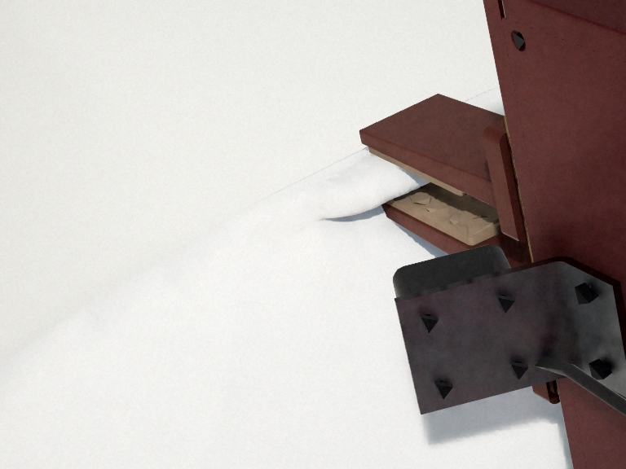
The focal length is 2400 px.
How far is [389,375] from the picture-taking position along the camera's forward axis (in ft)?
1.829

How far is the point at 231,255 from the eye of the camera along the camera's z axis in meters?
0.564

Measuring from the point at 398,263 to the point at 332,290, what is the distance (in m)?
0.018

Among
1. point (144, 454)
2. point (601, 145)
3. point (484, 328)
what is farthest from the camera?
point (144, 454)

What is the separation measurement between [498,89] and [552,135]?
123 millimetres

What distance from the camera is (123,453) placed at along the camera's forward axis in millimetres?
541

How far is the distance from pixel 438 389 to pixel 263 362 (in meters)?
0.075

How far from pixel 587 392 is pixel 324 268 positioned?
0.087 m

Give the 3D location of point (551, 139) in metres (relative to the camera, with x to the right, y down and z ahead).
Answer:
(0.047, -0.019, 0.471)

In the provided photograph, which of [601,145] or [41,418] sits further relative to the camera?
[41,418]

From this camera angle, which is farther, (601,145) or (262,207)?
(262,207)

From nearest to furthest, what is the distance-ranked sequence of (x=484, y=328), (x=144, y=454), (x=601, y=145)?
(x=601, y=145)
(x=484, y=328)
(x=144, y=454)

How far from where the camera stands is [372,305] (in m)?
0.564

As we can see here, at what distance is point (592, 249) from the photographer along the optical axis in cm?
47.5

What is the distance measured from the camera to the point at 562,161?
1.545ft

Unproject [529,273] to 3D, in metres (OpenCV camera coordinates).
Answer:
(0.044, 0.008, 0.484)

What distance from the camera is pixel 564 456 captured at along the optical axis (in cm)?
55.4

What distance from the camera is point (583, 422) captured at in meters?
0.509

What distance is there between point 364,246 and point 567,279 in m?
0.093

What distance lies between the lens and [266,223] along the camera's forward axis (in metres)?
0.565

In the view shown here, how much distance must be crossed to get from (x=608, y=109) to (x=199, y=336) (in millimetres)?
143

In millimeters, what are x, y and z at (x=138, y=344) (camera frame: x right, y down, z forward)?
(-40, 25, 553)

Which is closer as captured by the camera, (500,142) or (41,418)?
(500,142)
